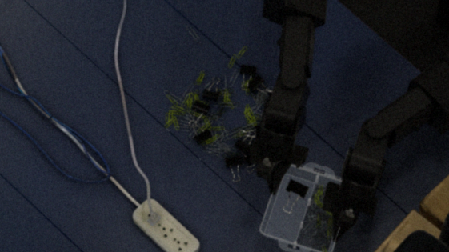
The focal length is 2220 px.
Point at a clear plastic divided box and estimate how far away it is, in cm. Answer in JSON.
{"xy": [306, 176], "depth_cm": 435.3}
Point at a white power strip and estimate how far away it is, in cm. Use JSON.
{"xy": [178, 248], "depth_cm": 433.7}
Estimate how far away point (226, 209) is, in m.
4.385
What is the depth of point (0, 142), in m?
4.437
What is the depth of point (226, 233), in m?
4.368
